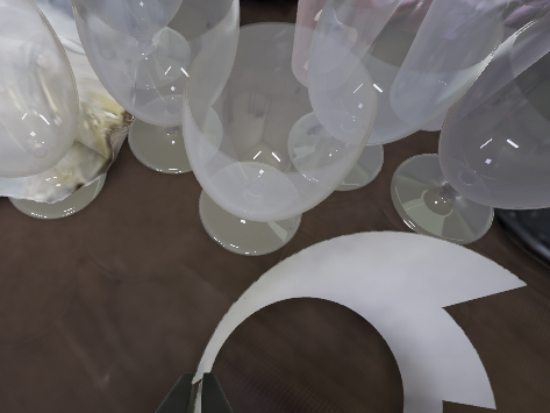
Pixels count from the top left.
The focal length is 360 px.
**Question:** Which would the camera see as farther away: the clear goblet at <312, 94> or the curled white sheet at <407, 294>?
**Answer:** The clear goblet.

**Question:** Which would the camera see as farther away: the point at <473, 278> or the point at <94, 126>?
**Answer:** The point at <94, 126>.

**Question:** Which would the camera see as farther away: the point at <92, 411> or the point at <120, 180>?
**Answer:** The point at <120, 180>.

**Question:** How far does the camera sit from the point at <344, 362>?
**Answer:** 20.5 cm.

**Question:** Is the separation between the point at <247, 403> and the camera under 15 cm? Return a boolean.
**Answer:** False

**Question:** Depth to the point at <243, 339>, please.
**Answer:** 19.9 cm.

